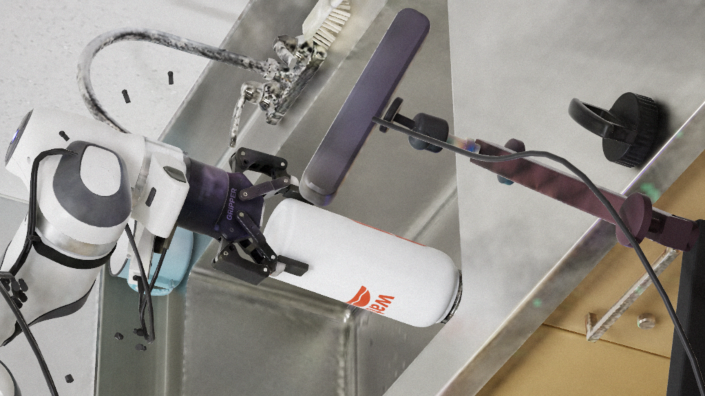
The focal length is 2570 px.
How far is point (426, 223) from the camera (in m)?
3.487
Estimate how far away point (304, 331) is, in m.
3.623
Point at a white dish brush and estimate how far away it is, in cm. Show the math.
Location: (320, 14)
Edge pixels: (311, 10), (341, 29)
Span in pixels = sqrt((341 - 311)^2 + (29 - 10)^2) = 36 px
Actual span ≈ 4.7 cm
Distance from the camera = focal length * actual span / span in pixels = 2570 * 4.7 / 36 = 335.5 cm
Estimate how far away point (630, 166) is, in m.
2.415
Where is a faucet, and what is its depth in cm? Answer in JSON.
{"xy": [277, 105], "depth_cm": 335.8}
